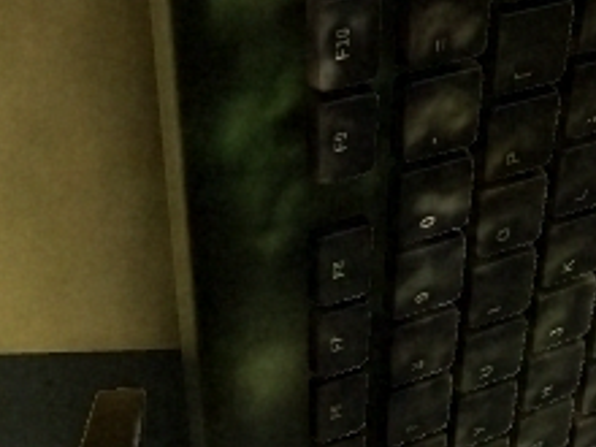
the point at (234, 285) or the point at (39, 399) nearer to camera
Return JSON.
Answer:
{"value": "point at (234, 285)"}
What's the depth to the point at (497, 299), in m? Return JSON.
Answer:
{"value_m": 0.221}
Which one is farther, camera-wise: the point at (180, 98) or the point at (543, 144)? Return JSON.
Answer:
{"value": "point at (543, 144)"}
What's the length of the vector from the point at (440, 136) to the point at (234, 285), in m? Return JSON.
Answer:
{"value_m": 0.048}
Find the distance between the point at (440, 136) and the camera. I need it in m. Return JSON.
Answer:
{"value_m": 0.189}
